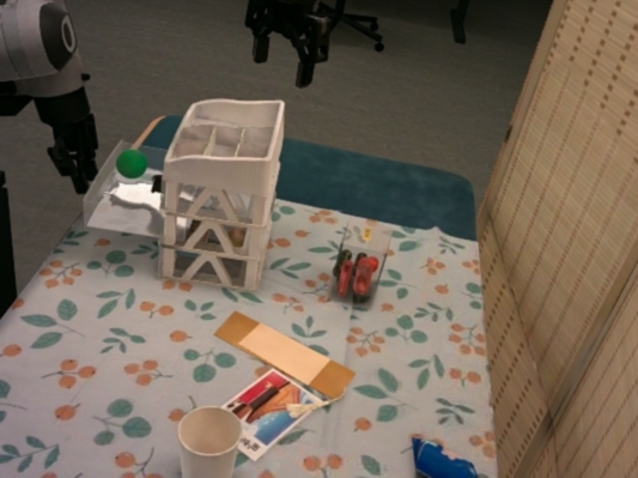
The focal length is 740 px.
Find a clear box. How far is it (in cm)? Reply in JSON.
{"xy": [348, 277], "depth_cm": 119.4}
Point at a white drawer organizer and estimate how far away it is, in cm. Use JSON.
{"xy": [198, 175], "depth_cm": 108.0}
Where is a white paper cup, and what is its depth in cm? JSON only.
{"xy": [207, 443], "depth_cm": 90.7}
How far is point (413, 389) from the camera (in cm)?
108.9
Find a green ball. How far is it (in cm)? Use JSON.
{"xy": [133, 162], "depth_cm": 124.5}
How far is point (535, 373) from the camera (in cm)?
153.8
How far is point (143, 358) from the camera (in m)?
1.034
